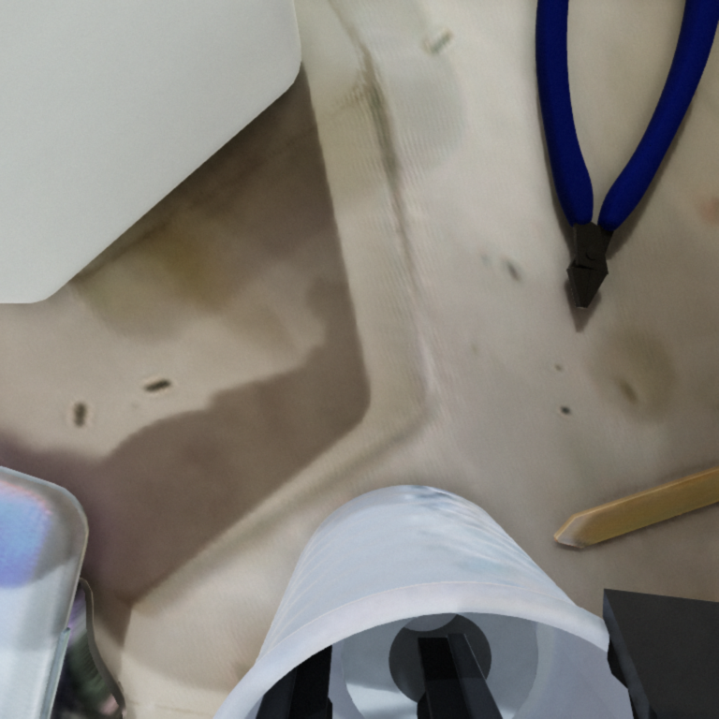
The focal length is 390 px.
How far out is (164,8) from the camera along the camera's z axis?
0.240 feet

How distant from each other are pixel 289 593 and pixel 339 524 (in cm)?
2.2

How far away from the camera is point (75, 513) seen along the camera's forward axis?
0.369 feet

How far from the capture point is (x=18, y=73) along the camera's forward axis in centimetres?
6.5

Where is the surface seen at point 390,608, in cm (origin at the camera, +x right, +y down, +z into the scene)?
(0.5, 4.1, 6.4)

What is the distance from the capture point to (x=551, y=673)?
11.2 centimetres

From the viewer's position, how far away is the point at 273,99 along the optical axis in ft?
0.393

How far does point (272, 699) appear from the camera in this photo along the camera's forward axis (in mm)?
82

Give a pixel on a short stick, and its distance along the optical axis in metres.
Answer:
(613, 522), 0.132 metres

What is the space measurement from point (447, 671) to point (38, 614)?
0.115 meters

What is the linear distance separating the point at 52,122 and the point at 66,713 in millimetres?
170

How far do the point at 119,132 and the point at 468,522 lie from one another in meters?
0.129

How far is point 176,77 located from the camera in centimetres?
8.8

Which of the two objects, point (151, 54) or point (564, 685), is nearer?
point (151, 54)

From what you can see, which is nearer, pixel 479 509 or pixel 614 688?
pixel 614 688

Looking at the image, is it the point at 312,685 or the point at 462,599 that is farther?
the point at 312,685

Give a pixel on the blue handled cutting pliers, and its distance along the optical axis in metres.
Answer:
[597,241], 0.121 metres

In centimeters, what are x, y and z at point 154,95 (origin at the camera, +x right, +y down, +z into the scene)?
(-4.6, -6.0, 8.8)

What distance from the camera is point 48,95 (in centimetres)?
7.2
